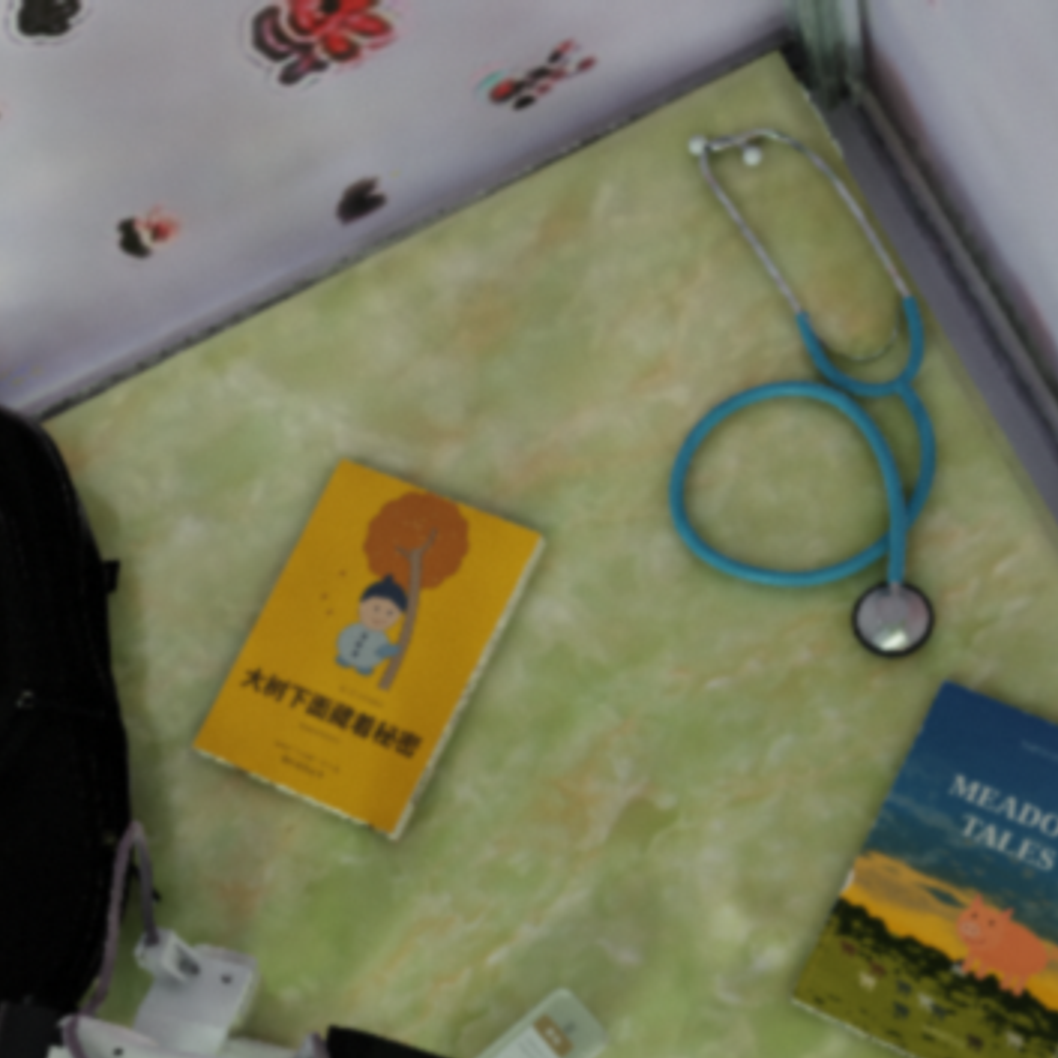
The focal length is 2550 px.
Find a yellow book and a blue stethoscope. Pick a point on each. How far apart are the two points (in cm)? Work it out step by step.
Yellow book: pixel (439, 606), depth ~ 154.7 cm
Blue stethoscope: pixel (897, 615), depth ~ 146.5 cm
Offset across the image ~ 25.9 cm
Depth offset = 154.7 - 146.5 = 8.2 cm
Straight-line distance = sqrt(offset across the image**2 + depth offset**2) = sqrt(25.9**2 + 8.2**2) = 27.2 cm
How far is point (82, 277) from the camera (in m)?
1.612
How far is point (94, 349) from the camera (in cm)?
168.7
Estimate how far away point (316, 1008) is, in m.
1.499
